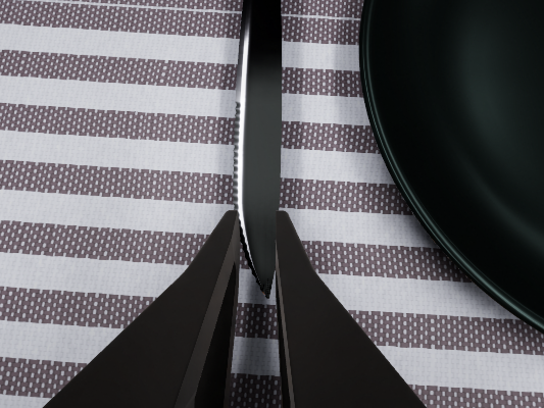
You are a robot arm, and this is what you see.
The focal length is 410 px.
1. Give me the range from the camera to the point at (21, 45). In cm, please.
16.5 centimetres.
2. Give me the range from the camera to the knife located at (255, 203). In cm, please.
12.7 centimetres.
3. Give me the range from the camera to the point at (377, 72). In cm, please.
14.1 centimetres.
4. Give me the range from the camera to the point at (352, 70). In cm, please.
16.1 centimetres.
